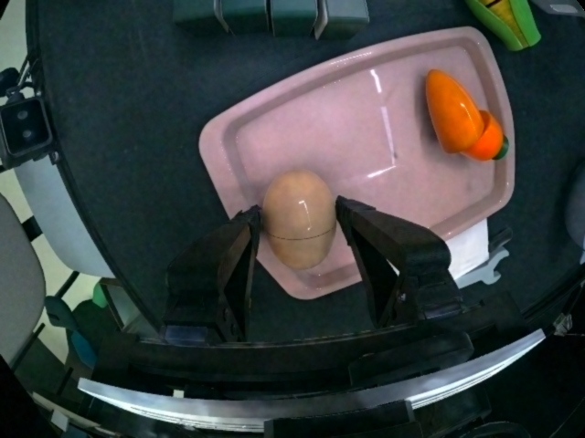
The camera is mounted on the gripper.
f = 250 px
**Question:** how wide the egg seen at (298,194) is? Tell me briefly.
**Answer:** Approximately 3.8 centimeters.

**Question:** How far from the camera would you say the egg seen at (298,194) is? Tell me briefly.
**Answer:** It's about 12.1 centimeters away.

